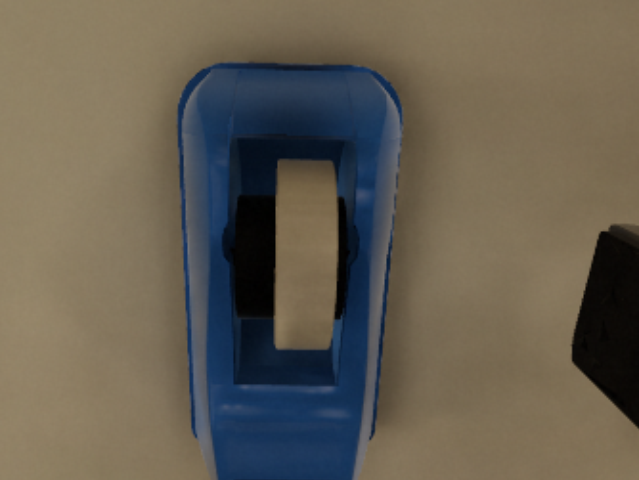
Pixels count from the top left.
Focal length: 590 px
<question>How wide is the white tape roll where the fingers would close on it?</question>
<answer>1.2 centimetres</answer>
